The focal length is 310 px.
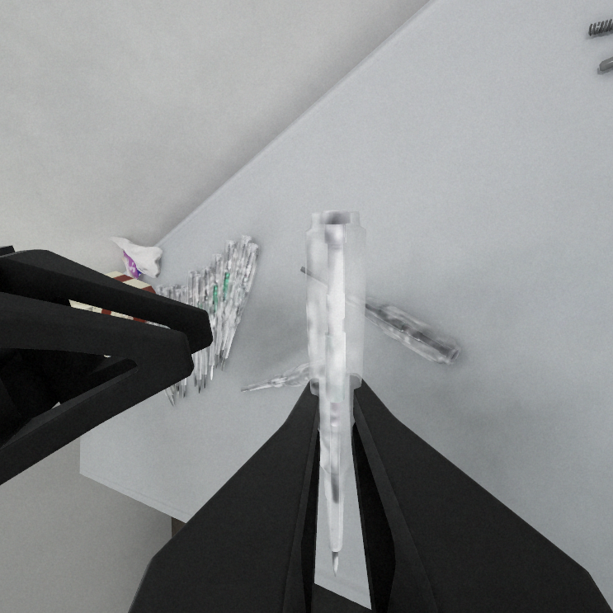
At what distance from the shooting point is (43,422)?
9.3cm

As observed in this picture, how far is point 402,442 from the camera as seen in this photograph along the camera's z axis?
0.208 feet

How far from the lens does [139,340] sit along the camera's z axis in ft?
0.30

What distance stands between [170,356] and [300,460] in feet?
0.18

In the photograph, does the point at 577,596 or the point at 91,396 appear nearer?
the point at 577,596

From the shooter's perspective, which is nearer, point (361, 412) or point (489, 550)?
point (489, 550)

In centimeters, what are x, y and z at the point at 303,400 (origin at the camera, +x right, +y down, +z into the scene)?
(-0.1, 2.8, 9.1)

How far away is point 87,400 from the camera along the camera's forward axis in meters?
0.09

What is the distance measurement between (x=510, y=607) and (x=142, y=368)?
95 mm

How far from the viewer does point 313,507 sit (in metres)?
0.09

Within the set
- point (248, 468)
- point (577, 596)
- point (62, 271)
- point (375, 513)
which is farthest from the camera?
point (62, 271)

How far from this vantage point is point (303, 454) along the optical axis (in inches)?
2.53

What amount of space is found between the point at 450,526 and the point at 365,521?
0.160ft

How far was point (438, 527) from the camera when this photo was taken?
43 millimetres

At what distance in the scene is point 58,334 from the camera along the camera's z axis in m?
0.08

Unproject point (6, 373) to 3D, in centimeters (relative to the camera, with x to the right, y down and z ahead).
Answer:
(-12.1, 2.7, 12.2)
